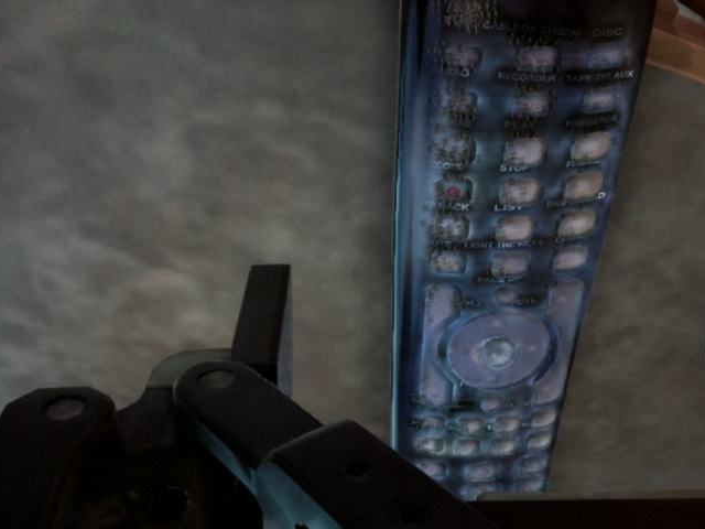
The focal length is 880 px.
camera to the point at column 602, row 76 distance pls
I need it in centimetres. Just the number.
17
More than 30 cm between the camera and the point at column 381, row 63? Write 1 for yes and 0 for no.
0
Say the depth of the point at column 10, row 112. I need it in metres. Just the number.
0.20
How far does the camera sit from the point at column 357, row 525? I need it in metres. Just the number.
0.08
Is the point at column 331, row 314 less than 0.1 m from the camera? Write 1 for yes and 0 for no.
0
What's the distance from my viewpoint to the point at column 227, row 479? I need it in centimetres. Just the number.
12
